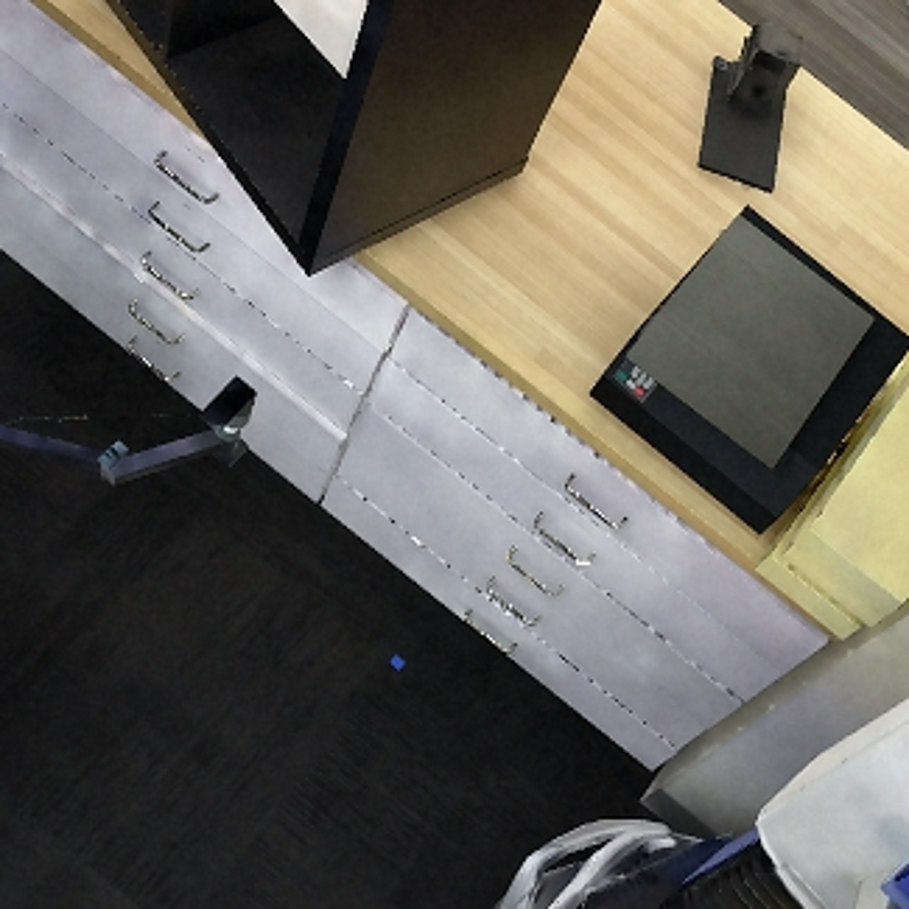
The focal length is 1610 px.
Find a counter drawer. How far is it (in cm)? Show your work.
Position in the image: (764, 608)
Edges: (400, 331), (807, 656)
Span in the image = √((807 − 400)² + (656 − 331)²) = 521 px
Actual span ≈ 76.3 cm
Distance = focal length × actual span ÷ span in the image = 1610 × 76.3 ÷ 521 = 235.8 cm
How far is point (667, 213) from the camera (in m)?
2.490
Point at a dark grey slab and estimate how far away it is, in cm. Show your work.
Position in the image: (748, 303)
Edges: (681, 285), (822, 394)
Span in the image = √((822 − 681)² + (394 − 285)²) = 178 px
Actual span ≈ 24.5 cm
Distance = focal length × actual span ÷ span in the image = 1610 × 24.5 ÷ 178 = 221.6 cm
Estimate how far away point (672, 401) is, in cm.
220.8
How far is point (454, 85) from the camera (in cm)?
201.3
